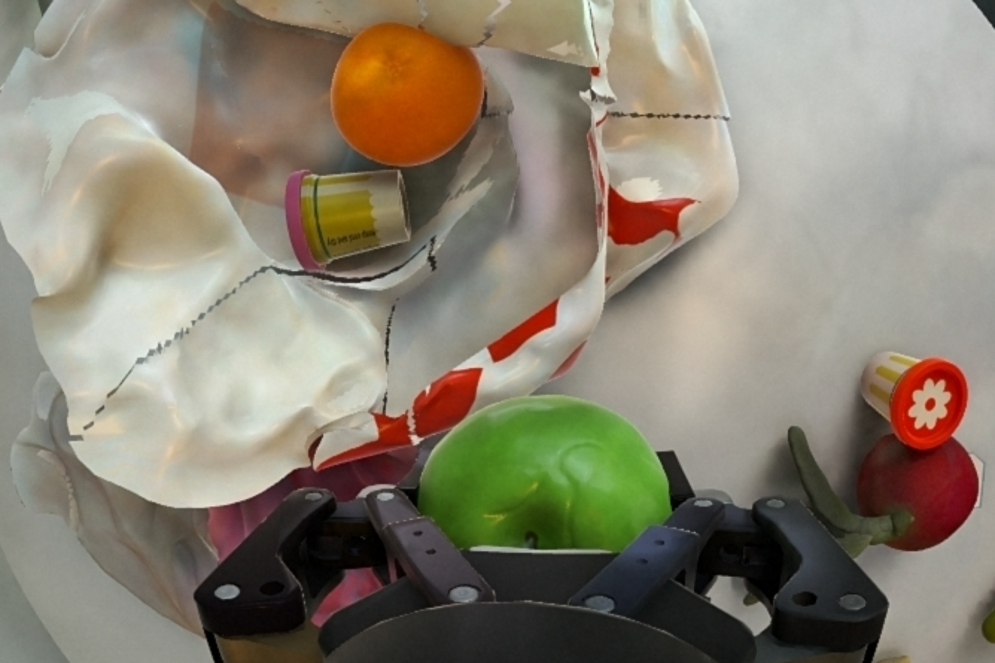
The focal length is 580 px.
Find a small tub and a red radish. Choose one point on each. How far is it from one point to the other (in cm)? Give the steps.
Small tub: at (344, 203), depth ≈ 26.2 cm
Red radish: at (889, 478), depth ≈ 28.6 cm
Difference in the image plane ≈ 32.9 cm
Depth difference = 28.6 - 26.2 = 2.4 cm
Total distance = sqrt(difference in the image plane^2 + depth difference^2) = sqrt(32.9^2 + 2.4^2) = 33.0 cm
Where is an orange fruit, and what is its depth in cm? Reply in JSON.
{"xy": [377, 79], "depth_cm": 23.5}
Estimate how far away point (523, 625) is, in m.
0.062
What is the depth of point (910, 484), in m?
0.276
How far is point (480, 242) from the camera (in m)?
0.299
